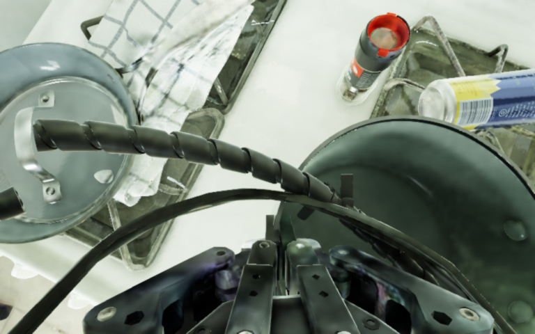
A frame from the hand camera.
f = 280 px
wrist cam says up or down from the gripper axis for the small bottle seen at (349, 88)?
The answer is up.
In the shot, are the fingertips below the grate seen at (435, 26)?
Yes.
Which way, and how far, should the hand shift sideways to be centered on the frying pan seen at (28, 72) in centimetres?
My estimate is 27.4 cm to the left.
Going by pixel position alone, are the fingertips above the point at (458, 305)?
Yes.
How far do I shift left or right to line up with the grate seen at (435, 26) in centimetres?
Maybe 20.0 cm to the right.
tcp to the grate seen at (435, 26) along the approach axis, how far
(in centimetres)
Approx. 21.5 cm.
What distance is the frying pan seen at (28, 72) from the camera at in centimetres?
The camera is 31.6 cm from the frying pan seen at (28, 72).
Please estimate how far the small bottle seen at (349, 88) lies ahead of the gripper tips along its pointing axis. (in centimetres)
Still 17.9 cm.
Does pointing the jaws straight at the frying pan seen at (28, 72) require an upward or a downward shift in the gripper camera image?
Direction: up.
